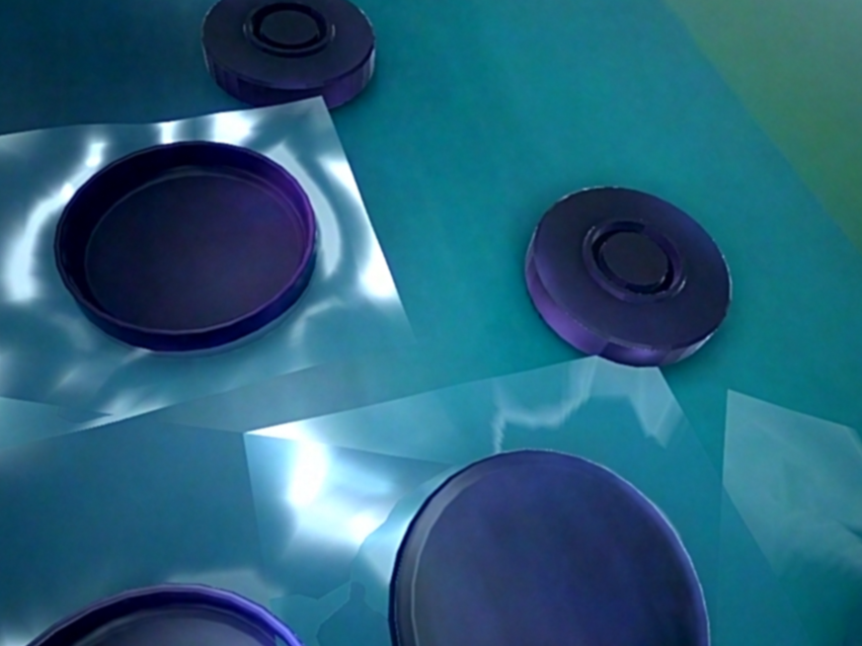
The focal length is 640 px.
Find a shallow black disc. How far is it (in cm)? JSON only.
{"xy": [197, 291], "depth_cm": 16.0}
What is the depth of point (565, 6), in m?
0.25
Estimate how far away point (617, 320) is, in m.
0.16
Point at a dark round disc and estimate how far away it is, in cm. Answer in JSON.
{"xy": [312, 35], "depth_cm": 20.4}
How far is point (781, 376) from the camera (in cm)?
17.2
